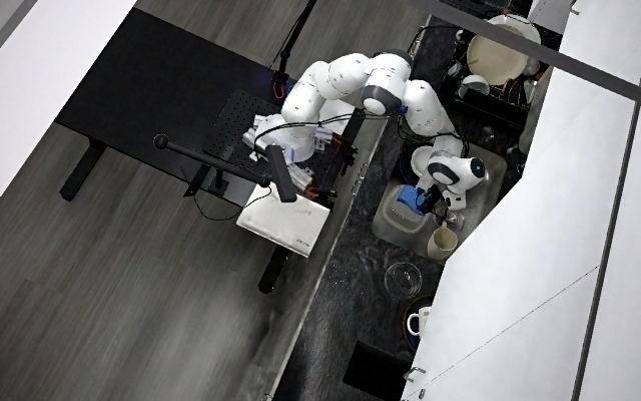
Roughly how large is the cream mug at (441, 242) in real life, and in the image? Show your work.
Real size ≈ 12.5 cm
Edge pixels: (429, 256), (452, 231)
Size in pixels = √((452 - 429)² + (256 - 231)²) = 34 px
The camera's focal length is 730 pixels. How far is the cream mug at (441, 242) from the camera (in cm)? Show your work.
Distance from the camera = focal length × real size / size in pixels = 730 × 12.5 / 34 = 268.4 cm
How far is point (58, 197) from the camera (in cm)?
328.4
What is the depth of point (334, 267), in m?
2.43
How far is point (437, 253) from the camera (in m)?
2.60
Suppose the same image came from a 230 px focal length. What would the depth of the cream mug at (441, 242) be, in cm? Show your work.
Distance from the camera = focal length × real size / size in pixels = 230 × 12.5 / 34 = 84.6 cm
